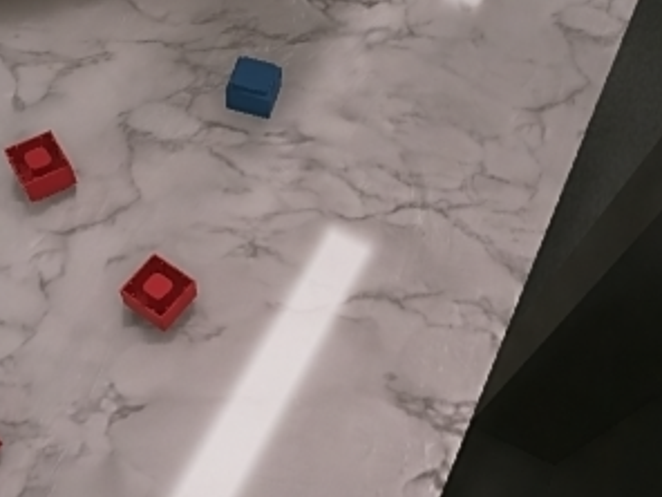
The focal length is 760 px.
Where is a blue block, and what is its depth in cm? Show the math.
Pixel: (258, 92)
Opposite edges: (246, 114), (260, 60)
Size in the image = √((260 - 246)² + (114 - 60)²) = 56 px
Physical size ≈ 3.7 cm
Distance = focal length · physical size / size in the image = 760 · 3.7 / 56 = 50.2 cm
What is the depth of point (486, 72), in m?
0.567
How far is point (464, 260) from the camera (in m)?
0.497
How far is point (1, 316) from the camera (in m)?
0.455
